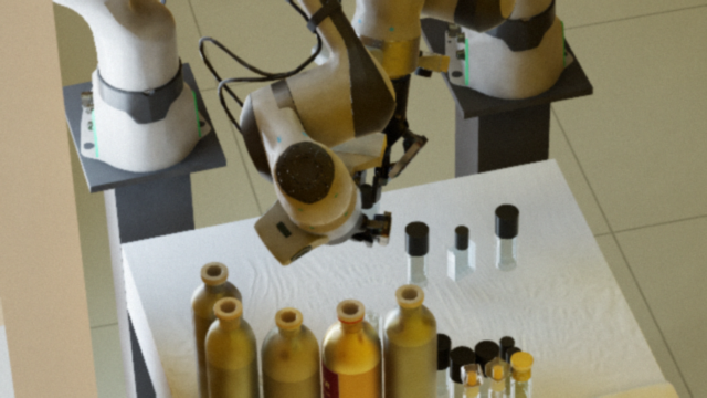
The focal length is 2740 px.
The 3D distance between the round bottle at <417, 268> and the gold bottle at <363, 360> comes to 0.30 meters.
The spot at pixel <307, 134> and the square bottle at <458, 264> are 0.48 meters apart.
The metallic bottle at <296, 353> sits 3.31 meters from the camera.
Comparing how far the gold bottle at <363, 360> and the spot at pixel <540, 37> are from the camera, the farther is the spot at pixel <540, 37>.
